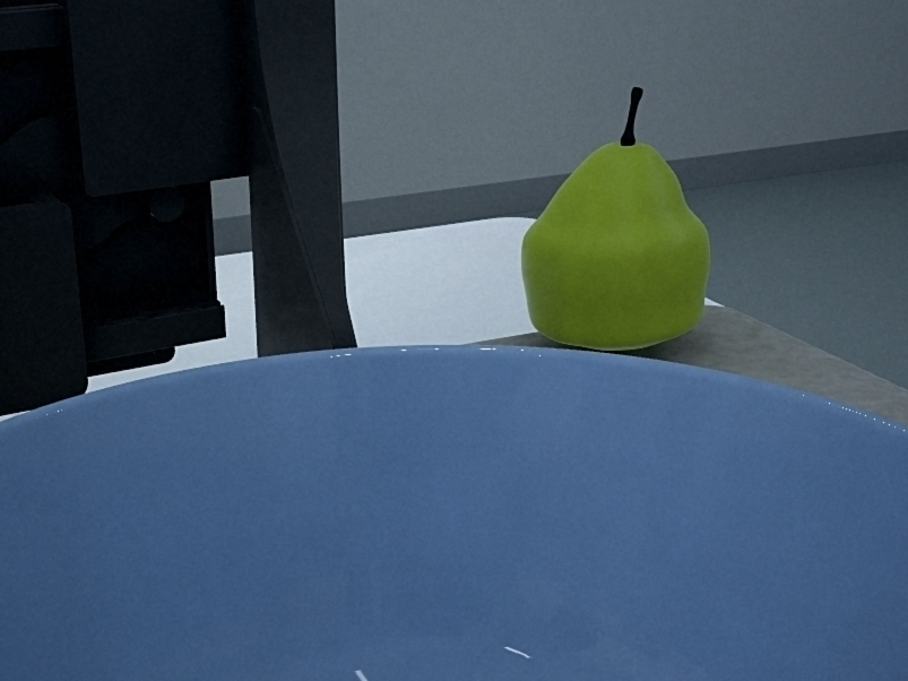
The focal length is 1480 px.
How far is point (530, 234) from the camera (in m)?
0.54
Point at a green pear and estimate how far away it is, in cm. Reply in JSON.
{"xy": [648, 281], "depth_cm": 51.4}
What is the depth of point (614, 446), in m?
0.30
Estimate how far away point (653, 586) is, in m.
0.29
